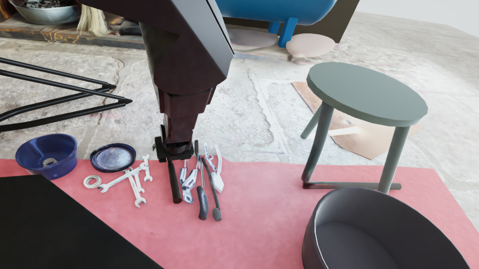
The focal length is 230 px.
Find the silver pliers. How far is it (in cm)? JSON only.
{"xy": [215, 177], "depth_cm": 70.0}
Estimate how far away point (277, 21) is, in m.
1.464
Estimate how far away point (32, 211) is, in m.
0.307
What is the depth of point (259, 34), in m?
1.553
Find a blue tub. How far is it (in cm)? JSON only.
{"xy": [44, 149], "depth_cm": 68.2}
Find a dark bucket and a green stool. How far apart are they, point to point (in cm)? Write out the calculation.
Dark bucket: pixel (350, 231), depth ≈ 64.2 cm
Green stool: pixel (338, 83), depth ≈ 52.8 cm
Difference in the image plane ≈ 38.6 cm
Depth difference = 64.2 - 52.8 = 11.4 cm
Straight-line distance = √(difference in the image plane² + depth difference²) = √(38.6² + 11.4²) = 40.2 cm
